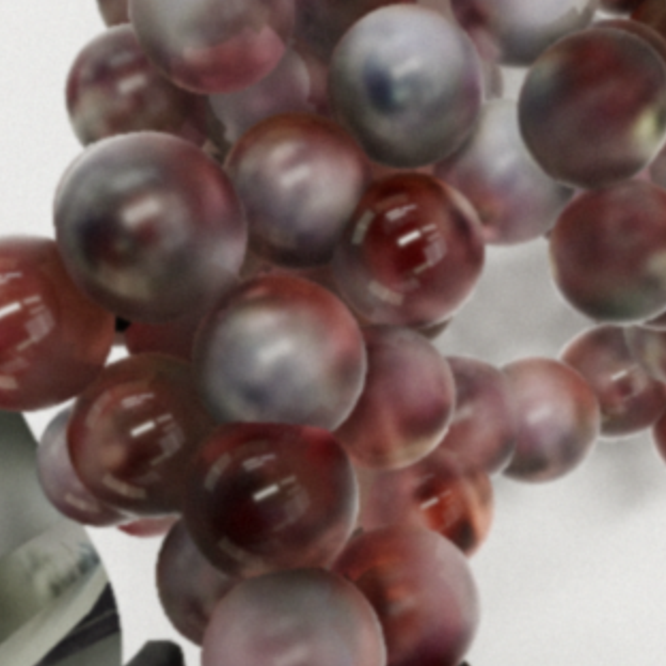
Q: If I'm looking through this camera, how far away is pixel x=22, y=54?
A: about 8 inches
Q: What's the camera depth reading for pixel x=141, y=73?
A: about 5 inches
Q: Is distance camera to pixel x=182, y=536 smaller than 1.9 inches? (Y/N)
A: N
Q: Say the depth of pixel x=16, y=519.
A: about 24 inches
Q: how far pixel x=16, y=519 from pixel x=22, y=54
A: about 18 inches
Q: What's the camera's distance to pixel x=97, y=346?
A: about 4 inches
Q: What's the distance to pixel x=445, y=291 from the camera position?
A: about 4 inches
